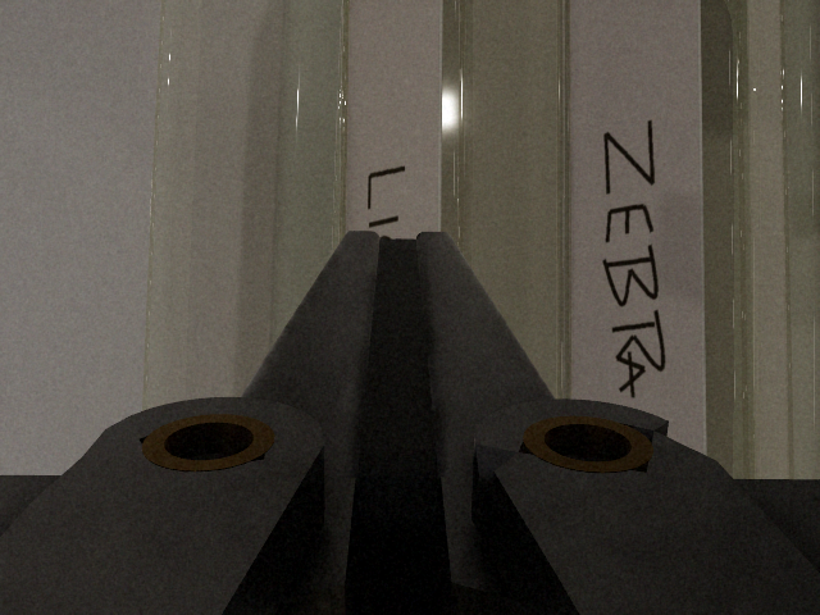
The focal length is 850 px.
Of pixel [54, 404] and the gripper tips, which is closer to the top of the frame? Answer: the gripper tips
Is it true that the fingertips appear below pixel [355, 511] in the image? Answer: no
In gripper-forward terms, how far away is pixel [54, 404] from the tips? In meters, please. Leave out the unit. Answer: 0.113
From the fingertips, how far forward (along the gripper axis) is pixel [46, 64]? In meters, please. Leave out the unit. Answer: 0.147
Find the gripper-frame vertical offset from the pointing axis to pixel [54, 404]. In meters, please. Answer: 0.060 down
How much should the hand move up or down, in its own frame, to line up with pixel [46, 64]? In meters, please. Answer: 0.030 up
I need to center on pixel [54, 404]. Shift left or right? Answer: left
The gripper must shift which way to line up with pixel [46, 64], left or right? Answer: left
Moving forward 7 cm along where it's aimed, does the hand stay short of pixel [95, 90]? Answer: yes
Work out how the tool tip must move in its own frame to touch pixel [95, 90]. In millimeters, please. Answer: 85 to the left; 23 up; 144 forward
